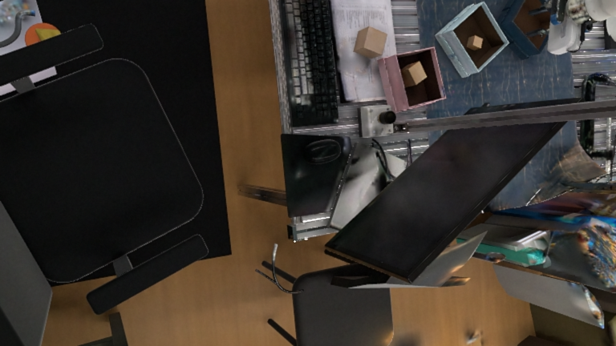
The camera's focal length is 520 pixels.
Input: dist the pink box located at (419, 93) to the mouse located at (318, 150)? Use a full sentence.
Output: A string stretched from the pink box located at (419, 93) to the mouse located at (318, 150) would measure 0.37m.
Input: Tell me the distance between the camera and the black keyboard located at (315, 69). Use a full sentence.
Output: The camera is separated from the black keyboard located at (315, 69) by 1.34m.
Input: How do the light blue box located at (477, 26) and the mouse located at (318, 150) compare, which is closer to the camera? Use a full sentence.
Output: Between the mouse located at (318, 150) and the light blue box located at (477, 26), the nearer to the camera turns out to be the mouse.
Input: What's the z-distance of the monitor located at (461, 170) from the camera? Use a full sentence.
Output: The camera sees the monitor located at (461, 170) at a depth of 1.11m.
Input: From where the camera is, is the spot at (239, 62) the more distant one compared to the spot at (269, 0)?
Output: yes
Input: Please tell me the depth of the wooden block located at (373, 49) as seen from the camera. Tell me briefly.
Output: The wooden block located at (373, 49) sits 1.36m from the camera.
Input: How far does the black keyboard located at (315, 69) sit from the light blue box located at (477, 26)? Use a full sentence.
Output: The distance separating the light blue box located at (477, 26) and the black keyboard located at (315, 69) is roughly 0.56m.
